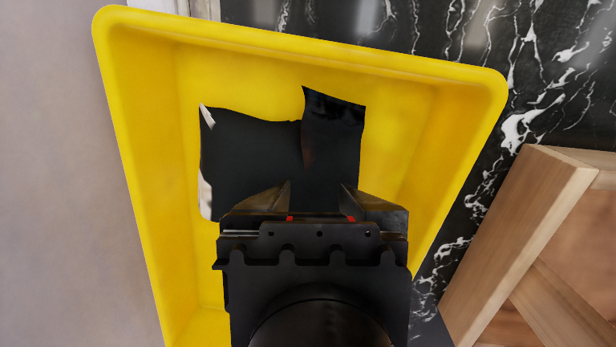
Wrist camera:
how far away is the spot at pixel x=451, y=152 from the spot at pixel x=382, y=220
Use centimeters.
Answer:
9.6
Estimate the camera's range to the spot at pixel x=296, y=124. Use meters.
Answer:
0.211
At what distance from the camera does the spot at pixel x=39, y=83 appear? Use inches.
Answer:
5.7
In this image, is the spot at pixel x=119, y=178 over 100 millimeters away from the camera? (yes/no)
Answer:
Yes.
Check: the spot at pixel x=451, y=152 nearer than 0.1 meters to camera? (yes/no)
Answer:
No.
